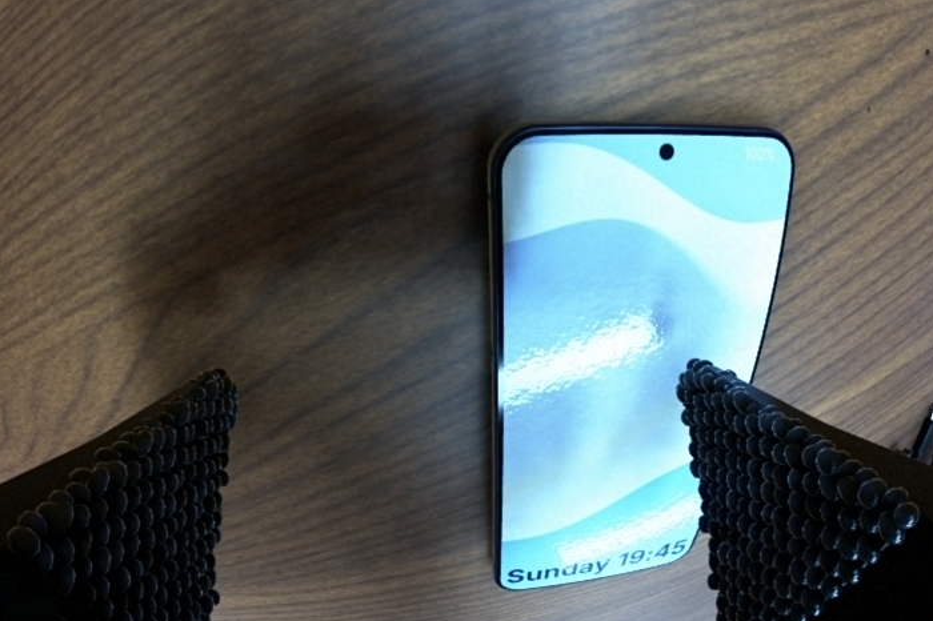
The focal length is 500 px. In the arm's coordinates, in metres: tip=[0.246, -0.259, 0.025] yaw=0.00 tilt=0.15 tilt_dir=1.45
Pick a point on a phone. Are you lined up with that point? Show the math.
Phone: at (692, 209)
Where the gripper would land: (456, 341)
Gap right in the image ≈ 0.052 m
Gap up in the image ≈ 0.036 m
Image right, in the arm's axes = (cos(yaw), sin(yaw)) = (cos(0.00), sin(0.00)) = (1.000, 0.000)
Image up, in the arm's axes = (-sin(yaw), cos(yaw)) = (0.000, 1.000)
Move = gap right × image right + gap up × image up = 0.052 × (1.000, 0.000) + 0.036 × (0.000, 1.000) = (0.052, 0.036) m
New position = tip + move = (0.246, -0.259) + (0.052, 0.036) = (0.298, -0.223) m
Distance to move = √(0.052² + 0.036²) = 0.063 m
Lined up (within 0.02 m)? 0.063 ≥ 0.02, so no
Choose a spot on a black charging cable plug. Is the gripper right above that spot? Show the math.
Black charging cable plug: at (927, 427)
Where the gripper would land: (456, 341)
Gap right in the image ≈ 0.222 m
Gap up in the image ≈ -0.066 m
Image right, in the arm's axes = (cos(yaw), sin(yaw)) = (cos(0.00), sin(0.00)) = (1.000, 0.000)
Image up, in the arm's axes = (-sin(yaw), cos(yaw)) = (0.000, 1.000)
Move = gap right × image right + gap up × image up = 0.222 × (1.000, 0.000) + (-0.066) × (0.000, 1.000) = (0.222, -0.066) m
New position = tip + move = (0.246, -0.259) + (0.222, -0.066) = (0.468, -0.325) m
Distance to move = √(0.222² + (-0.066)²) = 0.232 m
Lined up (within 0.02 m)? 0.232 ≥ 0.02, so no
